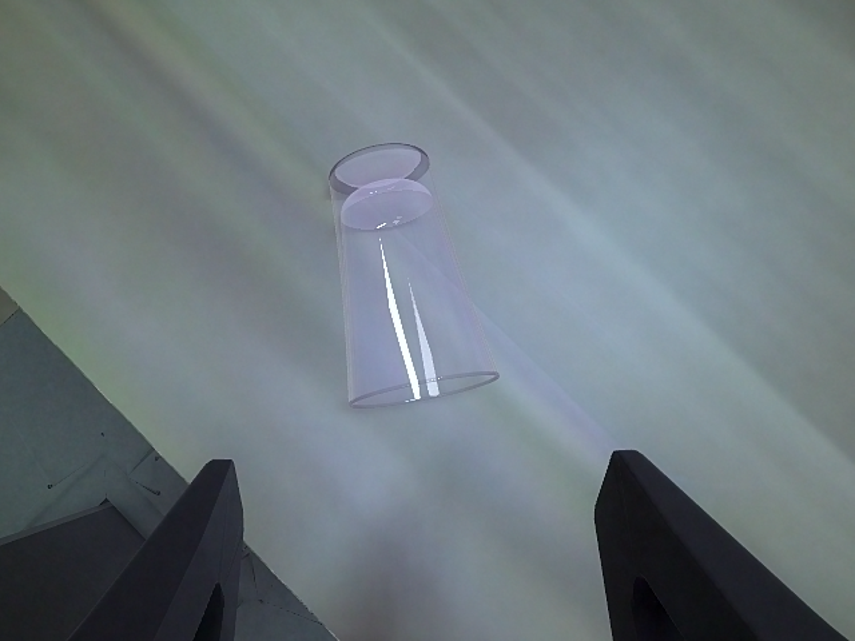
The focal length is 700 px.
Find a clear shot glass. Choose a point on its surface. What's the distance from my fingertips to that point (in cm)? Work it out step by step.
Where the fingertips would meet: pixel (418, 485), depth ≈ 9.5 cm
Clear shot glass: pixel (445, 353), depth ≈ 14.0 cm
Forward = object depth − fingertip depth = 14.0 − 9.5 = 4.5 cm
Right of the fingertips ≈ 0.8 cm
Down from the fingertips ≈ -1.6 cm
Straight-line distance = √(forward² + right² + down²) = √(4.5² + 0.8² + (-1.6)²) = 4.8 cm
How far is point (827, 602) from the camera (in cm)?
16.5
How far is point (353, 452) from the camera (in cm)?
16.9
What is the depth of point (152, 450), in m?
0.651
